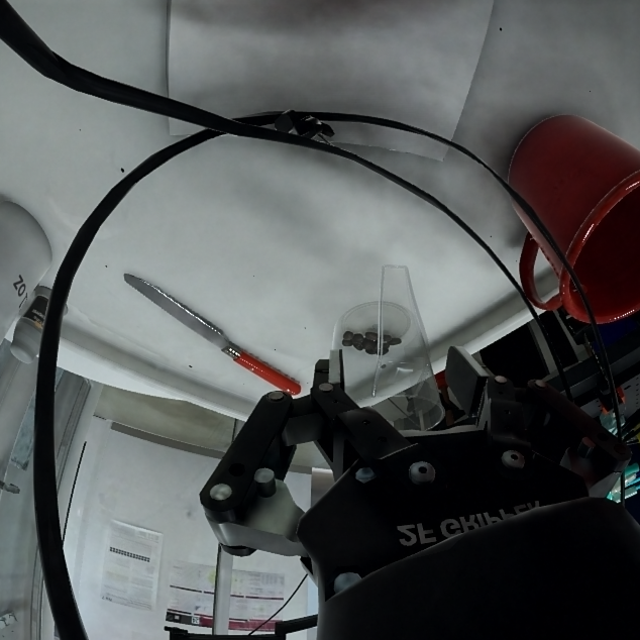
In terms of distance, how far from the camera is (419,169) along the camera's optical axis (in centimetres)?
15.1

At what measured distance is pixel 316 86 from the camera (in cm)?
11.6

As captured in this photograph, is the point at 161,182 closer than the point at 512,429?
No

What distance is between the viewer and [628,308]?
11.1cm

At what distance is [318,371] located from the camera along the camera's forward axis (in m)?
0.14

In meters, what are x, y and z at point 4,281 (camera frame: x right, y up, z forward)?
(-0.221, 0.027, 0.141)

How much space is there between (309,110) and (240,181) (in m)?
0.06

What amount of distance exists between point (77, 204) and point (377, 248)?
21.0 cm

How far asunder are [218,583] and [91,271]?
176.8 cm

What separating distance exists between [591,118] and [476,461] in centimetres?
19.1

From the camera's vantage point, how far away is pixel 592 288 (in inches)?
5.06

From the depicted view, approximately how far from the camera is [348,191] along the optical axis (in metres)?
0.16

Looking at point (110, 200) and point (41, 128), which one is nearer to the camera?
point (110, 200)

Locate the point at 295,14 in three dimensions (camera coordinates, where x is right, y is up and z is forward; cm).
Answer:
(-1.1, 12.9, 8.9)

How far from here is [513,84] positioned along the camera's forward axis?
105 millimetres

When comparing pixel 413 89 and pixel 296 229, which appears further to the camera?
pixel 296 229

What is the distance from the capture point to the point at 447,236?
0.18m
